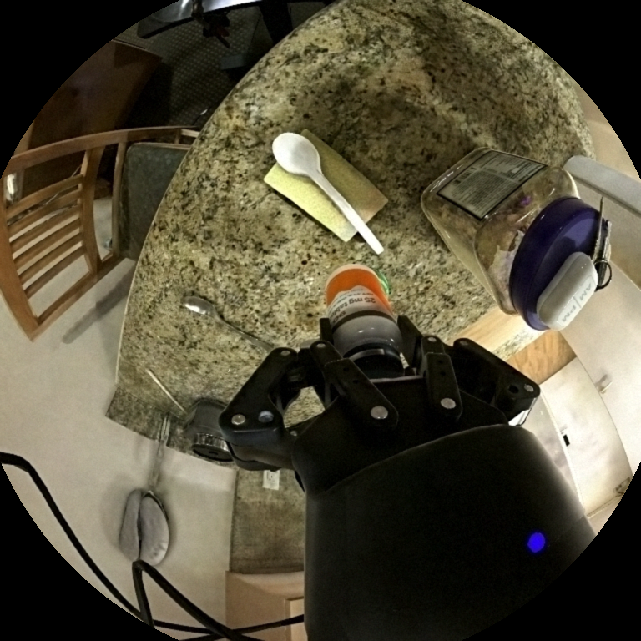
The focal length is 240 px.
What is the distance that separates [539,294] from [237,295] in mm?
344

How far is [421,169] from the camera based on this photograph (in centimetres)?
21.6

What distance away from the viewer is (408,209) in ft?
0.823

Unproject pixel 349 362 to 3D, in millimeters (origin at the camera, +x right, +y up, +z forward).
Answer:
(12, -18, 100)

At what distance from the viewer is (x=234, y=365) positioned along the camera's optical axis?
437 millimetres

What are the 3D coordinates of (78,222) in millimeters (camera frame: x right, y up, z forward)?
(-692, 281, 398)

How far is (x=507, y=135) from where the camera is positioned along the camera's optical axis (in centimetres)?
16.8

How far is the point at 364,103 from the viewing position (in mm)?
171

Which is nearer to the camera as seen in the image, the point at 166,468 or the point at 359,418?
the point at 359,418

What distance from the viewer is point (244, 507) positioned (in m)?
0.580

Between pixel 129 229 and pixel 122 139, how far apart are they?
0.278 meters

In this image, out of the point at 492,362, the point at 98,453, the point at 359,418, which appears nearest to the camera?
the point at 359,418

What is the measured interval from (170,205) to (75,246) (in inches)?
35.48

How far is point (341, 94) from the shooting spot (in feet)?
0.539

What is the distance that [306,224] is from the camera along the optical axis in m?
0.264

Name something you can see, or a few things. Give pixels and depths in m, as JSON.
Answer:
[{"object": "small white rounded block", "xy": [580, 267], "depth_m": 0.085}, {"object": "wooden chair", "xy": [137, 166], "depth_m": 0.424}, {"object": "silver spoon", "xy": [194, 302], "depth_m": 0.323}]

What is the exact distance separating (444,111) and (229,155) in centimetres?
23.9

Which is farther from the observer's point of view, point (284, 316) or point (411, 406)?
point (284, 316)
